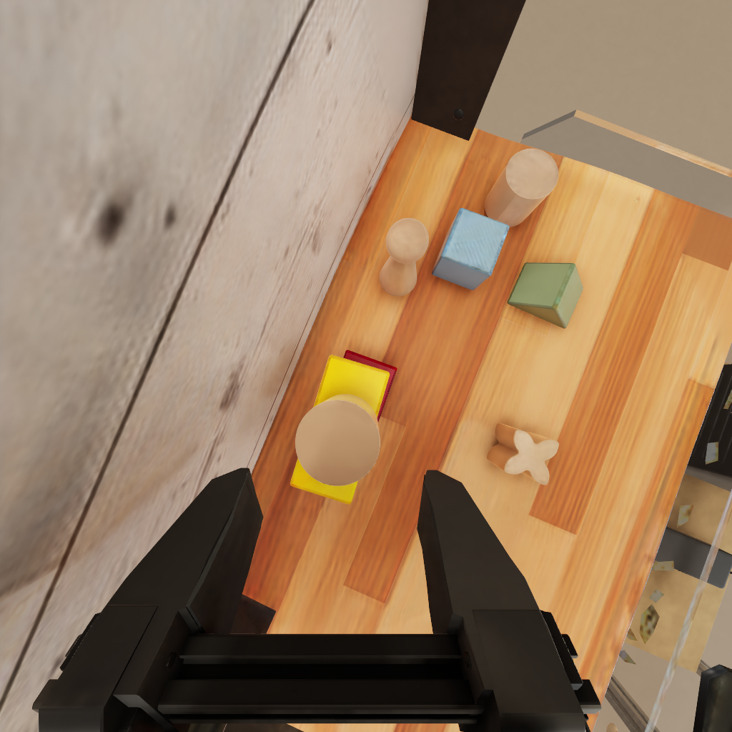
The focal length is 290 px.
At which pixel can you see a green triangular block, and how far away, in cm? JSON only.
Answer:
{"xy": [561, 294], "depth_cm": 16.8}

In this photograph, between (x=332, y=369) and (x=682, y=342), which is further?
(x=682, y=342)

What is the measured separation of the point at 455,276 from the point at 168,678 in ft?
0.621

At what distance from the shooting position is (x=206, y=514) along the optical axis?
75 mm

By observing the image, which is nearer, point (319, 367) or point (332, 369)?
point (332, 369)

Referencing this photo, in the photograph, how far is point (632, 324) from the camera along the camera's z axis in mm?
186

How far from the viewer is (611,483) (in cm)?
18.1

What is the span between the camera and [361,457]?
0.097m

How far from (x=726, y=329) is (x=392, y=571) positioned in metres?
0.258

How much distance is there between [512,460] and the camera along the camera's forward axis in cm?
15.9

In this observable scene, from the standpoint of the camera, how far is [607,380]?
184 millimetres

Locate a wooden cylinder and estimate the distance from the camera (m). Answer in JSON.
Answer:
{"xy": [326, 451], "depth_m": 0.098}

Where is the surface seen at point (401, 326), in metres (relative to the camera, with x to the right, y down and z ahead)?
(0.023, -0.026, 0.189)

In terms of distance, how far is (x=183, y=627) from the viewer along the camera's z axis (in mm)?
58

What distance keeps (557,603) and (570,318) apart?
175 millimetres

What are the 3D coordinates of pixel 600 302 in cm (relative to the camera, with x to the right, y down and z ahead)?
(15.0, -4.0, 18.7)

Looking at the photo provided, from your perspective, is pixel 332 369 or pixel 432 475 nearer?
pixel 432 475

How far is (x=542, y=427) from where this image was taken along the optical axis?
184 millimetres

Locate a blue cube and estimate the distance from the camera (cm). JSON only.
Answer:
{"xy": [475, 231], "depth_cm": 16.1}

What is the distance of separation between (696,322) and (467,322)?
144 millimetres
